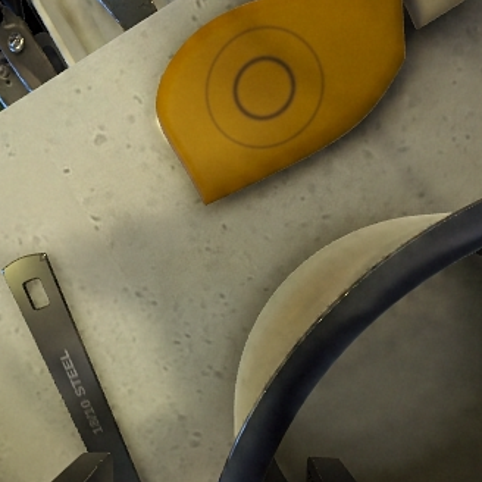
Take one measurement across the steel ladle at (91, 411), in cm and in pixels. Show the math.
Actual size ≈ 1.8 cm
Endpoints: (73, 420), (108, 404)
Apparent size = sqrt((108 - 73)^2 + (420 - 404)^2) = 38 px
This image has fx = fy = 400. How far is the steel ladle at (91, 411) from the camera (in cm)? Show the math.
Distance from the camera = focal length * actual size / apparent size = 400 * 1.8 / 38 = 18.9 cm
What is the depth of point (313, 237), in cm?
17.1
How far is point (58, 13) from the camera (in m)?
0.288
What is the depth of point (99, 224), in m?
0.171
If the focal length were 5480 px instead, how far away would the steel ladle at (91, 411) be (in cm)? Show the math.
Distance from the camera = focal length * actual size / apparent size = 5480 * 1.8 / 38 = 259.6 cm
